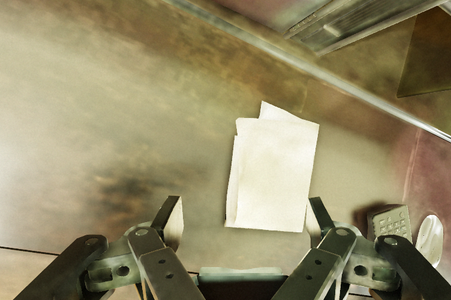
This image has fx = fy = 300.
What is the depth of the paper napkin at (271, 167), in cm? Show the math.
Physical size ≈ 12.0 cm
Edges: (264, 229), (279, 107)
Apparent size = √((279 − 264)² + (229 − 107)²) = 123 px
Distance from the camera = focal length × physical size ÷ apparent size = 300 × 12.0 ÷ 123 = 29.3 cm
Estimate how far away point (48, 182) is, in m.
0.230
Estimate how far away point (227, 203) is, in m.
0.284
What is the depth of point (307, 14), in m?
0.251
